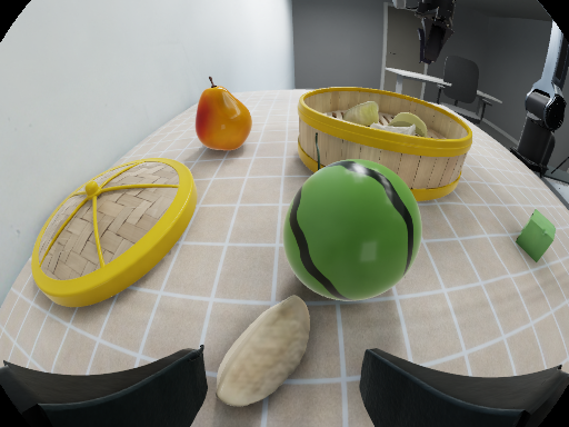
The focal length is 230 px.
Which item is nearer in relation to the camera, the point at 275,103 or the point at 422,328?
the point at 422,328

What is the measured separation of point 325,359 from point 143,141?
1.509 ft

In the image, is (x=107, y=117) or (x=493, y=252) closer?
(x=493, y=252)

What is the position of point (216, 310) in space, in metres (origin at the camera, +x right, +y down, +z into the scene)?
(-0.042, 0.059, 0.126)

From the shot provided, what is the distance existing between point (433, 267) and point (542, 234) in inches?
5.32

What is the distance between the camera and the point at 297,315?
10.2 cm

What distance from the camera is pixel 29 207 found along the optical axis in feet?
0.498

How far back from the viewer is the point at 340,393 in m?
0.086

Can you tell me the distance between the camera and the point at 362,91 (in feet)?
1.036

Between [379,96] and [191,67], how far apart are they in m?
0.526

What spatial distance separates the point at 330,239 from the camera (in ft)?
0.296

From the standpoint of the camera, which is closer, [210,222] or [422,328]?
[422,328]

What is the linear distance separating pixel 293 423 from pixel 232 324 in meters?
0.066

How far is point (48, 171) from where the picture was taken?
0.179 meters

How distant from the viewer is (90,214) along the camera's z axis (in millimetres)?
154

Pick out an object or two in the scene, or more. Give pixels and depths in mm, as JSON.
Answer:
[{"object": "green block", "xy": [535, 239], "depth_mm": 121}, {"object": "green striped watermelon", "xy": [343, 256], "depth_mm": 89}, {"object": "beige dumpling", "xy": [249, 359], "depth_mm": 84}, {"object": "yellow rimmed bamboo steamer lid", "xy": [96, 239], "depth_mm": 136}, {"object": "orange red pear", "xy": [217, 103], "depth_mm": 253}]

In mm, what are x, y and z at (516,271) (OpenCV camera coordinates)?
(201, 51, 120)

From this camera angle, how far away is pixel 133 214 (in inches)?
6.36
